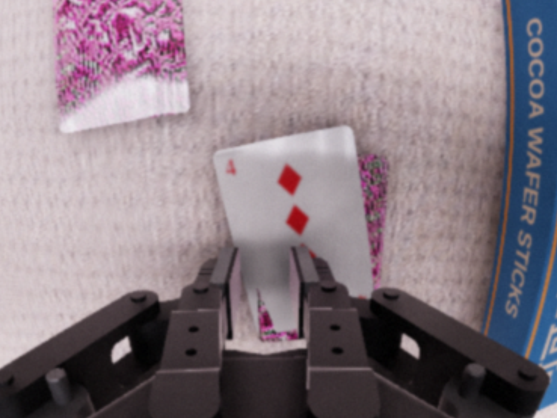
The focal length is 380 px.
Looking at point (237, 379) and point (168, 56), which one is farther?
point (168, 56)

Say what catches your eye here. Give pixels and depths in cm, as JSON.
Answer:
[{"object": "blue box", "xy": [554, 181], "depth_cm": 12.4}, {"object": "pink patterned rectangle", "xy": [378, 174], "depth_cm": 15.7}, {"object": "pink card", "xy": [104, 65], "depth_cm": 13.9}]

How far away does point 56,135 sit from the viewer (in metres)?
0.149

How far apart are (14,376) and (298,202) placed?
0.120 metres

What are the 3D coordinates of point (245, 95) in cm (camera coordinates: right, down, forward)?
(-1.3, -4.6, 15.0)

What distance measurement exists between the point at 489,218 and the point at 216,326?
14.7 centimetres

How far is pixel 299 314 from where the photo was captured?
4.83 inches

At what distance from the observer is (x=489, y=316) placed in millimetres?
174

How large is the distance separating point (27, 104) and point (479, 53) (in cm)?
20.5

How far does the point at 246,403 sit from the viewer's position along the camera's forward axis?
0.066 m

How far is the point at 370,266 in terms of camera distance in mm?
166

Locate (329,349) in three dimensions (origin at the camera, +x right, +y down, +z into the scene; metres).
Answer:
(0.011, 0.029, 0.074)

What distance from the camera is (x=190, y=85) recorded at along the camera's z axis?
0.148 metres

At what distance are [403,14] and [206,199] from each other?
117 millimetres

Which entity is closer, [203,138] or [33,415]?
[33,415]

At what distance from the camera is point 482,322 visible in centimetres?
18.3

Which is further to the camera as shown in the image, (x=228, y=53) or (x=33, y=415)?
(x=228, y=53)

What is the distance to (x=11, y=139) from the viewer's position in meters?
0.147
